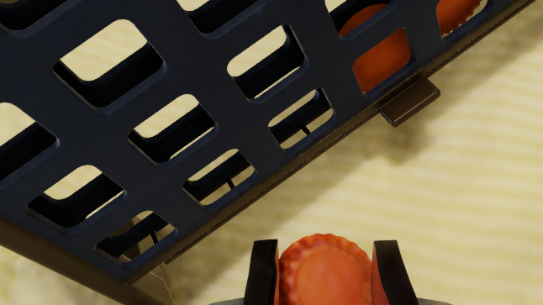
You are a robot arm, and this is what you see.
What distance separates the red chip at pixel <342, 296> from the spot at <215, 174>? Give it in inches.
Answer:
I'd say 2.8 inches.
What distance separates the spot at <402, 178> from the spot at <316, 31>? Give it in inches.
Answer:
I'd say 3.3 inches.
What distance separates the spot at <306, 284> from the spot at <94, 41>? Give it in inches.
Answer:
I'd say 9.3 inches.
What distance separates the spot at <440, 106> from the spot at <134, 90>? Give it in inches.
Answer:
I'd say 5.7 inches.
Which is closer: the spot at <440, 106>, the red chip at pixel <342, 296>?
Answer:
It looks like the red chip at pixel <342, 296> is nearer.
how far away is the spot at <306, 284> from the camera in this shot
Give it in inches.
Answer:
6.7 inches from the camera.
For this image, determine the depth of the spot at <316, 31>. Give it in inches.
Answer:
Looks like 6.7 inches.
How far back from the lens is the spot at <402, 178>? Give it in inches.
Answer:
That's 9.0 inches.
